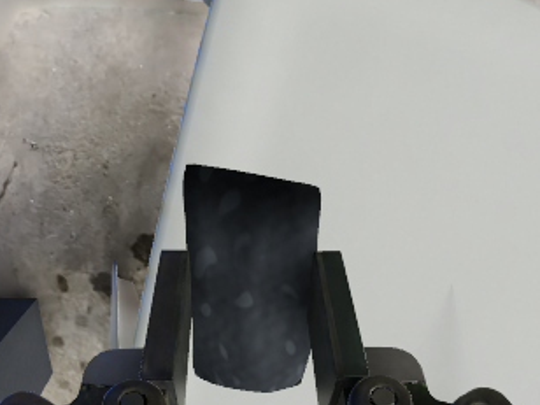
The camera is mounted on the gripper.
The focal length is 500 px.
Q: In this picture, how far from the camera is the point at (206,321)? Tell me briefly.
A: Depth: 12.8 centimetres.
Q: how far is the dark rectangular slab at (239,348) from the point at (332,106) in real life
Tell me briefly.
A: 14.7 centimetres
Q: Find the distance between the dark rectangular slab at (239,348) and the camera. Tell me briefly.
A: The depth is 12.8 centimetres.
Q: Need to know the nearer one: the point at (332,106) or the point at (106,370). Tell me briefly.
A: Should be the point at (106,370).
